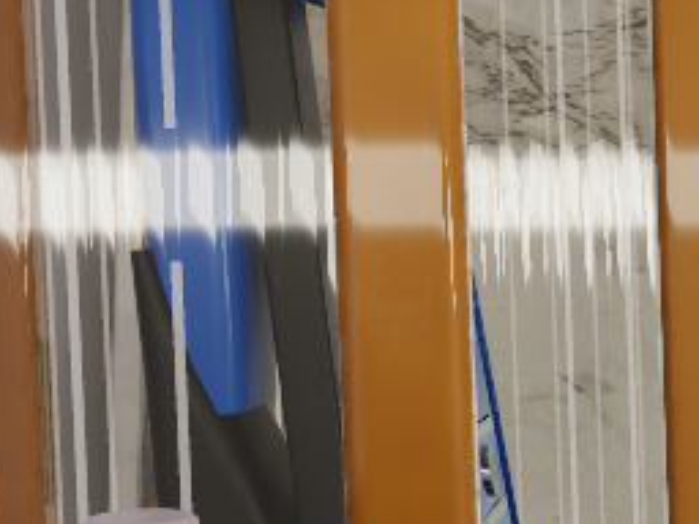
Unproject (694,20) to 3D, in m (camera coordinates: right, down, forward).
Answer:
(0.058, -0.041, 0.277)

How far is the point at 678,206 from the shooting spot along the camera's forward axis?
278 mm

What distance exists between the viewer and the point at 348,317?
14.9 cm

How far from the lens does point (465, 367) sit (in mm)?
149

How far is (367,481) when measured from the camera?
14.9 cm

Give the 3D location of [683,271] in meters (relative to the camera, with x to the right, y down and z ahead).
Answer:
(0.057, 0.002, 0.278)

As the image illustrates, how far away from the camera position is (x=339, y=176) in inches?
5.89

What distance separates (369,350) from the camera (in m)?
0.15

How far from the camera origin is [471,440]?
5.87 inches

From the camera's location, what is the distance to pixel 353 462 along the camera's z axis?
15.0 cm

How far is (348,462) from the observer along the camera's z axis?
15.0cm
